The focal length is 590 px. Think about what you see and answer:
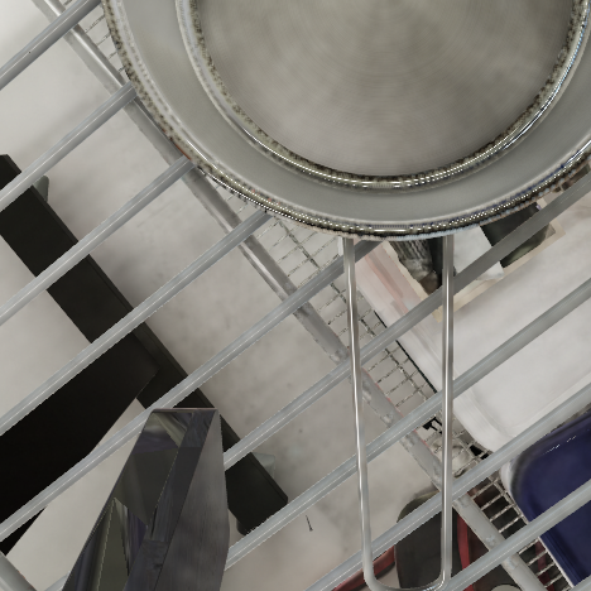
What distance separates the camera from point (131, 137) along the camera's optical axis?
84.2 centimetres

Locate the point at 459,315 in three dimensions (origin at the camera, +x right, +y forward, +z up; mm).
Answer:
(159, 560, -16)

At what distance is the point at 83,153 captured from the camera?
0.855 meters

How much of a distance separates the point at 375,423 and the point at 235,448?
2.625 feet

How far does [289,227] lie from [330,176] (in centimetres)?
73.2

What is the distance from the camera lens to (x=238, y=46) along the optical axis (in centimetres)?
12.1

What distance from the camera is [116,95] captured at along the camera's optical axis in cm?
12.9

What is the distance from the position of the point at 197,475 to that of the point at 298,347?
83.9 centimetres

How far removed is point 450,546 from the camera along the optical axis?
0.118 metres

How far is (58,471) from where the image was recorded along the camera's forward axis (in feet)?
1.955

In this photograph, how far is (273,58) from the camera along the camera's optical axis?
121 mm

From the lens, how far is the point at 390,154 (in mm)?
124

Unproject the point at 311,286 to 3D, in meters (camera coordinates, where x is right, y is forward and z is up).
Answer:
(0.004, 0.136, 0.003)

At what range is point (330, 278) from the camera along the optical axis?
13.5 centimetres

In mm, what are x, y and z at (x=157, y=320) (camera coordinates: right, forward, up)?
(-201, 912, -29)
